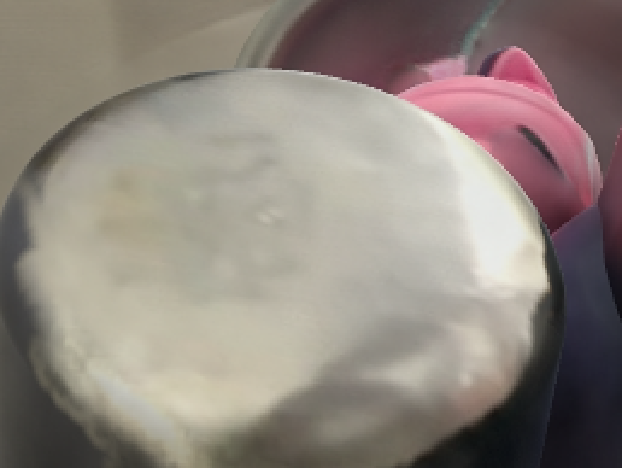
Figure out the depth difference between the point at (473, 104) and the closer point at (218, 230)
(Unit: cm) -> around 9.0 cm
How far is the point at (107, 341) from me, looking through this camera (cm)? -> around 24.2 cm
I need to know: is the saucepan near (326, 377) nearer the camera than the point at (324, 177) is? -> yes
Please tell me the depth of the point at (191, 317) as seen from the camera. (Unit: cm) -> around 24.8 cm
